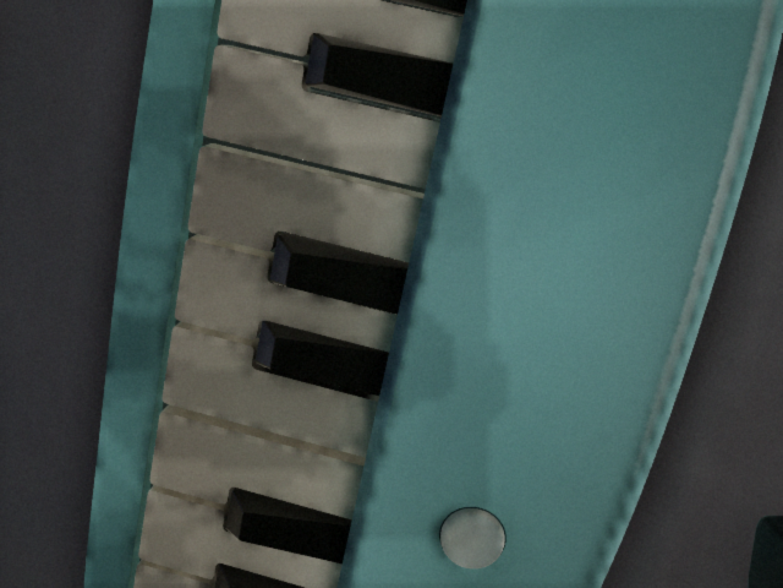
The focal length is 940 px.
Q: Need the left-right offset of the spot at (649,521) wrt the fingertips. Report lengths in centimeters.
A: The off-center distance of the spot at (649,521) from the gripper centerline is 5.0cm to the right.
Q: Need the left-right offset of the spot at (187,521) wrt the fingertips. Report lengths in centimeters.
A: The off-center distance of the spot at (187,521) from the gripper centerline is 3.2cm to the left.
Q: Need the left-right offset of the spot at (311,300) wrt the fingertips. Report lengths in centimeters.
A: The off-center distance of the spot at (311,300) from the gripper centerline is 0.9cm to the left.
Q: Along the approach vector, what's the offset from the TCP to the spot at (649,521), in centimeters?
A: To be level with the spot at (649,521), the gripper must still advance 5.9cm.
Q: would 3.2cm of forward travel leave the gripper short of the spot at (311,300)
True or false?
A: true
Q: Along the approach direction, how far is the spot at (187,521) past the fingertips, in centimeters?
A: The approach depth from the fingertips to the spot at (187,521) is about 4.8cm.
Q: Please tell me if, in the camera image, the end effector must shift up or down to be aimed at the spot at (311,300).
A: Pointing the TCP at the spot at (311,300) means moving it in the image up.
